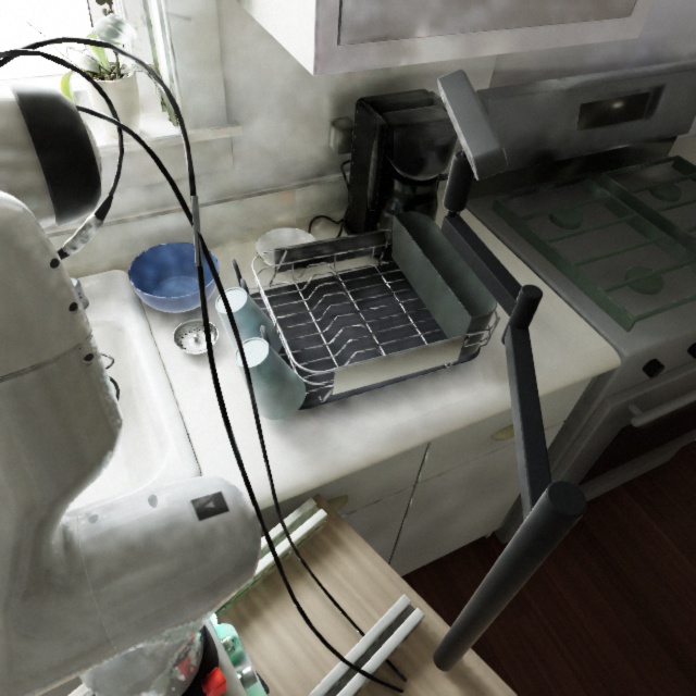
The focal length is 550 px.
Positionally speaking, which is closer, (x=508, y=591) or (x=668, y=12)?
(x=508, y=591)

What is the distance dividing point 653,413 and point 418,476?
1.795 feet

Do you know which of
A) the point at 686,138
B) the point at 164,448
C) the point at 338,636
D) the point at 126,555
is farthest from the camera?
the point at 686,138

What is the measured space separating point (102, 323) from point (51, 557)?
74.7cm

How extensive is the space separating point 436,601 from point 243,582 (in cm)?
135.9

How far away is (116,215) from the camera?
3.665ft

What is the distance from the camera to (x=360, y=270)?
116.4cm

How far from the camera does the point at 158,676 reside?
1.570 feet

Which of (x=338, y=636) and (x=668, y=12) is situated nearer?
(x=338, y=636)

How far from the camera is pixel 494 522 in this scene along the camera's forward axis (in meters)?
1.596

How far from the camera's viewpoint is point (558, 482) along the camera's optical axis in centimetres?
43.9

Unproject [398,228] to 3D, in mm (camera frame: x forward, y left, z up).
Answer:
(1093, -100, 235)

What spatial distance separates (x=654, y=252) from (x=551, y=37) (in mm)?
661

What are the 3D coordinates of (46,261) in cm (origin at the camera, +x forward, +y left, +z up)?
(34.2, 18.6, 5.3)

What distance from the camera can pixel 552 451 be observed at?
4.537 feet

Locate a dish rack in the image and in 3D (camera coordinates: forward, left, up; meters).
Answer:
[388,369], at (0.911, -0.067, -0.035)

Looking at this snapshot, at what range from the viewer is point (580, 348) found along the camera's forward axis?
1102mm

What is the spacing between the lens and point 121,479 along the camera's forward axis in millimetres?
1040
